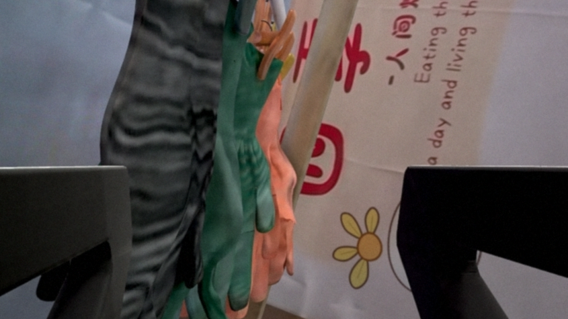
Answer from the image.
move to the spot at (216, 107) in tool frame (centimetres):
left 1.0 / down 1.8 / forward 13.0
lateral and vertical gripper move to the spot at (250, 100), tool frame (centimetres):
right 1.0 / down 4.0
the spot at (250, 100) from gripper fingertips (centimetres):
23.6
